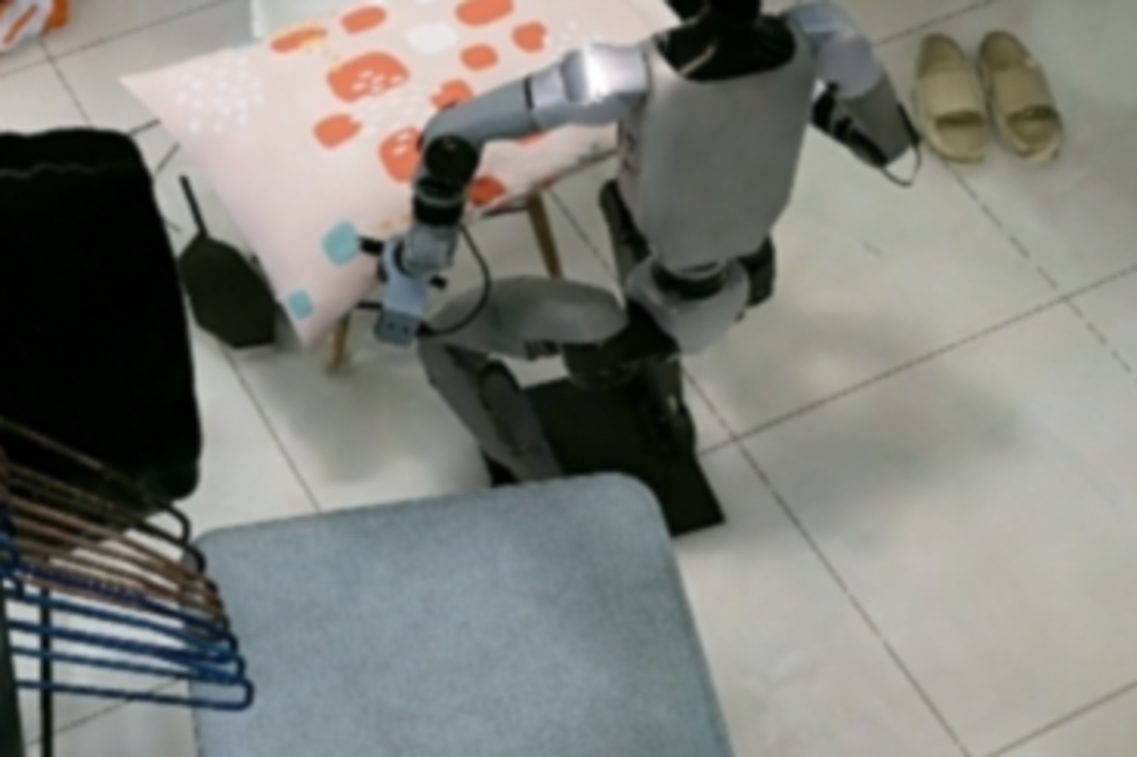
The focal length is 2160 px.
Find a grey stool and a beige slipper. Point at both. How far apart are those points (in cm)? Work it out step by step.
Grey stool: at (514, 690), depth ≈ 250.1 cm
Beige slipper: at (1039, 115), depth ≈ 356.5 cm
Difference in the image plane ≈ 123.3 cm
Depth difference = 356.5 - 250.1 = 106.4 cm
Total distance = √(difference in the image plane² + depth difference²) = √(123.3² + 106.4²) = 162.9 cm
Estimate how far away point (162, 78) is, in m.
2.836
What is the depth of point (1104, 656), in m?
2.987
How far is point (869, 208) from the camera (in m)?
3.468
